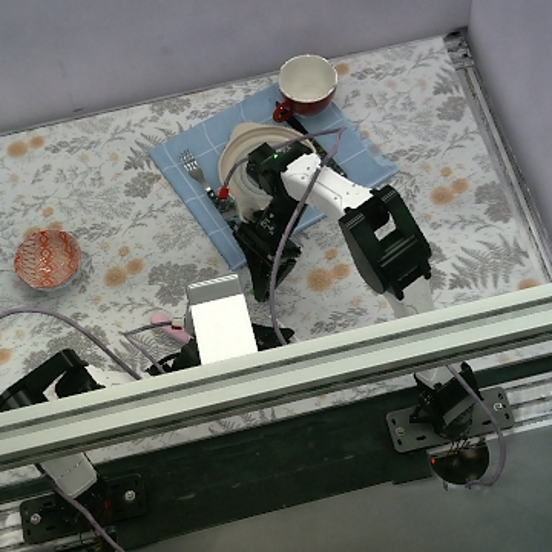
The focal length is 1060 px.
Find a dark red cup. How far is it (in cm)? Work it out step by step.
Location: (319, 80)
Edges: (305, 55), (305, 118)
Apparent size = 118 − 55 = 63 px
Physical size ≈ 12.3 cm
Depth = focal length × physical size / apparent size = 1060 × 12.3 / 63 = 207.0 cm
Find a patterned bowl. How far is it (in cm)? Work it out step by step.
Location: (49, 252)
Edges: (18, 249), (78, 269)
Apparent size = √((78 − 18)² + (269 − 249)²) = 63 px
Physical size ≈ 11.0 cm
Depth = focal length × physical size / apparent size = 1060 × 11.0 / 63 = 185.1 cm
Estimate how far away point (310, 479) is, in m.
1.699
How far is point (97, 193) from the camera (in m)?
1.981
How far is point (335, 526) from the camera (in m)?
1.665
